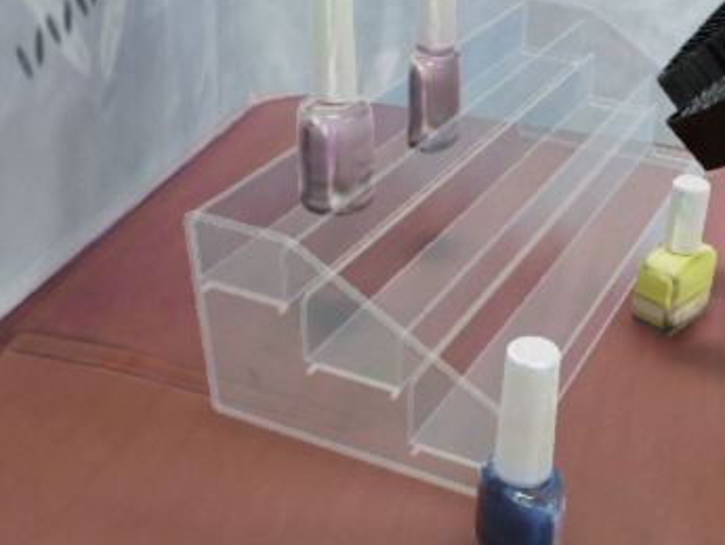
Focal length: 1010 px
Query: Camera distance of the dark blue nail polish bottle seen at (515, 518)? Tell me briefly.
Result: 11.5 in from the camera.
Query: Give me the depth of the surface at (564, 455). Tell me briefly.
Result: Approximately 14.5 in.
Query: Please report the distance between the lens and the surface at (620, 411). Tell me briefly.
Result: Maybe 15.4 in.
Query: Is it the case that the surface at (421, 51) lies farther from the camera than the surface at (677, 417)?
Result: Yep.
